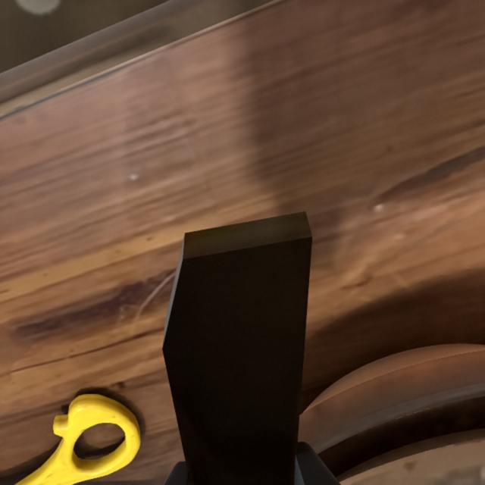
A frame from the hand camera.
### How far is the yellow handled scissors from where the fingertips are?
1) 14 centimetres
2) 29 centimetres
1)

